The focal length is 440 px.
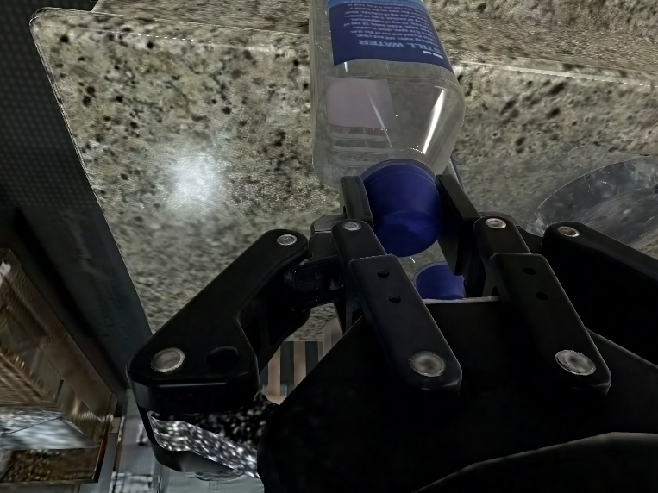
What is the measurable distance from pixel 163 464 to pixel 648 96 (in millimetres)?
450

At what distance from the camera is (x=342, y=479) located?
0.07m

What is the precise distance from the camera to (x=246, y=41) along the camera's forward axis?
318mm

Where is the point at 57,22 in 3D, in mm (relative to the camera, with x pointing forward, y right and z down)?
(300, -187, -154)

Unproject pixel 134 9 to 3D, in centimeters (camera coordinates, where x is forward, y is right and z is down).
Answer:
(34.5, -15.5, -18.9)

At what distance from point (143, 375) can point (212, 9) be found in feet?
1.20

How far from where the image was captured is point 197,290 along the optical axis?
22.25 inches

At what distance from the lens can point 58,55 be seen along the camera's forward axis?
31.5 centimetres

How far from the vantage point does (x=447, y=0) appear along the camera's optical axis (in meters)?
0.41

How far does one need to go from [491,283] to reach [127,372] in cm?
8.3

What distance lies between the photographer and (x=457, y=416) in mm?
74

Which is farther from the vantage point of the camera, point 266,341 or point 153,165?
point 153,165

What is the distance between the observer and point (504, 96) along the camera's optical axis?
1.191 feet

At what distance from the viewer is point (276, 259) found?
11.2 centimetres

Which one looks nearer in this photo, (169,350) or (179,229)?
(169,350)

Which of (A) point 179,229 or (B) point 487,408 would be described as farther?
(A) point 179,229

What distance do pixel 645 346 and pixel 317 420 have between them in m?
0.09
